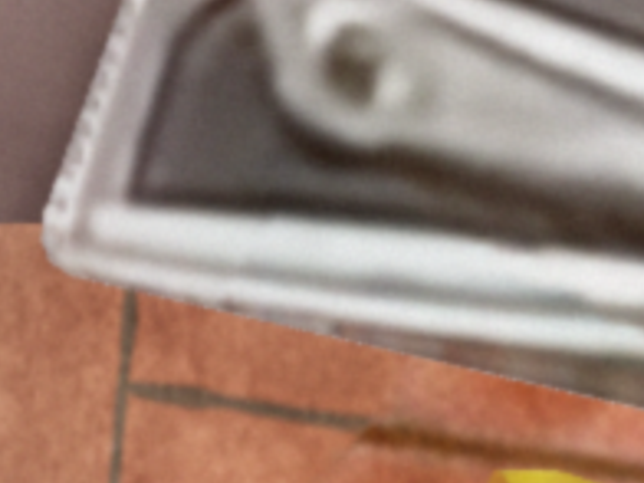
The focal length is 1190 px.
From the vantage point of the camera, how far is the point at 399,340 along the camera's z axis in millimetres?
219

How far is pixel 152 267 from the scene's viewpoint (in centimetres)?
23.9

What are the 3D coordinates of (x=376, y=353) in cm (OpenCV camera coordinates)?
(2.6, 5.4, 58.9)

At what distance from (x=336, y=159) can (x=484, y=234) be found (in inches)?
1.25

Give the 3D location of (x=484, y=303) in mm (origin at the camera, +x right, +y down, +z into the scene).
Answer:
(28, 11, 213)

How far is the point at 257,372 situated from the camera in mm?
615

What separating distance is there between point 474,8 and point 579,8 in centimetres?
1.9

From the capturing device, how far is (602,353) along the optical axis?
205 mm

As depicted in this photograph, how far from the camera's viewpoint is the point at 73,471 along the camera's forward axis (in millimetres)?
659

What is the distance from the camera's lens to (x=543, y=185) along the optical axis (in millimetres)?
210

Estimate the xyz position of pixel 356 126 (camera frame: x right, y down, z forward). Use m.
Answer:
(0.006, -0.022, 0.224)

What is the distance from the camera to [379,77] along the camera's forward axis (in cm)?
22.3

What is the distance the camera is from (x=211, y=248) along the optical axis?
23.5 cm

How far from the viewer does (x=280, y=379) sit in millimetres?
610
